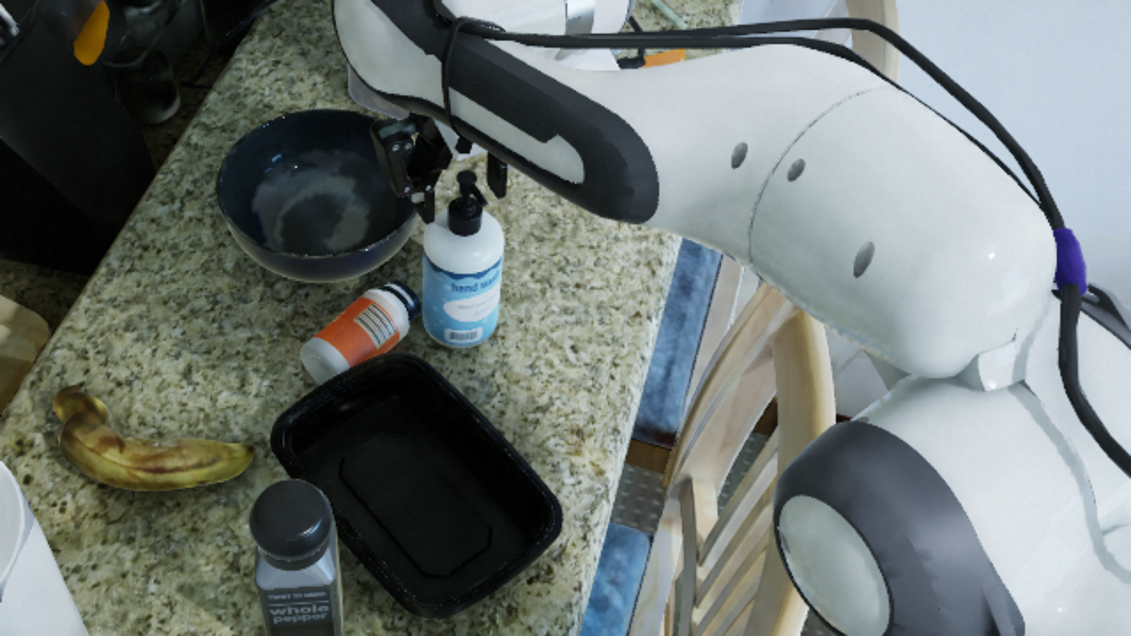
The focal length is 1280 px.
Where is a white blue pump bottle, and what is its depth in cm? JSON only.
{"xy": [455, 318], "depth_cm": 108.5}
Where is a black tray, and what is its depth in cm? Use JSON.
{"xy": [380, 439], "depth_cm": 105.3}
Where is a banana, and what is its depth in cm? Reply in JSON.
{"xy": [136, 454], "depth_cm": 98.4}
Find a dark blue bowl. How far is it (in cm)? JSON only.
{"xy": [294, 212], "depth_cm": 118.9}
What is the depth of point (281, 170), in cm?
120.3
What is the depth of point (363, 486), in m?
1.024
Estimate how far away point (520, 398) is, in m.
1.096
